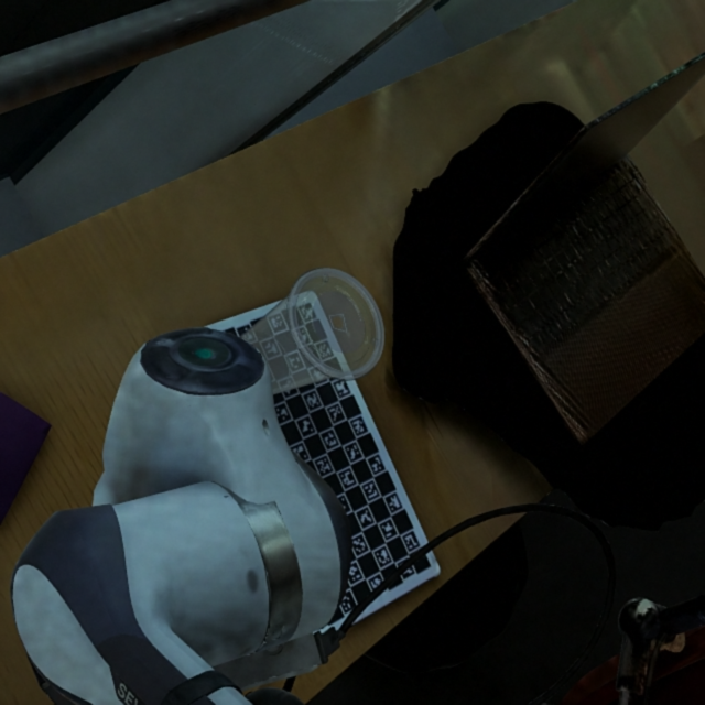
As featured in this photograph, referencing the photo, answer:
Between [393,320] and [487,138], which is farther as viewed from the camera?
[487,138]

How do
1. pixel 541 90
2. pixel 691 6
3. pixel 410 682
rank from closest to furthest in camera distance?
pixel 541 90 → pixel 691 6 → pixel 410 682

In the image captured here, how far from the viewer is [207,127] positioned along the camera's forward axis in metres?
1.712

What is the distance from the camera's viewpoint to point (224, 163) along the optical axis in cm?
134.2

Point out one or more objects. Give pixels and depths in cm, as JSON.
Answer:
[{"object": "laptop", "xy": [633, 284], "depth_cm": 157.8}, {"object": "plastic cup", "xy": [312, 316], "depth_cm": 117.7}]

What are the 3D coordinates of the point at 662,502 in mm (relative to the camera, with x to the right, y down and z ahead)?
(337, 163, 1521)

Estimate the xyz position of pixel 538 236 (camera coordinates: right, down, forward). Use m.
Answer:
(0.200, -0.125, 1.504)

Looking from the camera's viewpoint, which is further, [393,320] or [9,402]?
[393,320]

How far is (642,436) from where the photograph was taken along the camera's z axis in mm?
1523

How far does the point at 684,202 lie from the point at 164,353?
115.2 cm

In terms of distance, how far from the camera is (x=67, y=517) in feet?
2.308

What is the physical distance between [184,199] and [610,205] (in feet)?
1.777

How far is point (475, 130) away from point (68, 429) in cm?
64.3

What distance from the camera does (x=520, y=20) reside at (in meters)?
2.594

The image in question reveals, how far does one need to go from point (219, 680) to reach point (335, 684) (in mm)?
1519

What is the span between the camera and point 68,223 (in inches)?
77.95

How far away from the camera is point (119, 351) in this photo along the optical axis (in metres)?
1.206

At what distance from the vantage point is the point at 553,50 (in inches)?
67.28
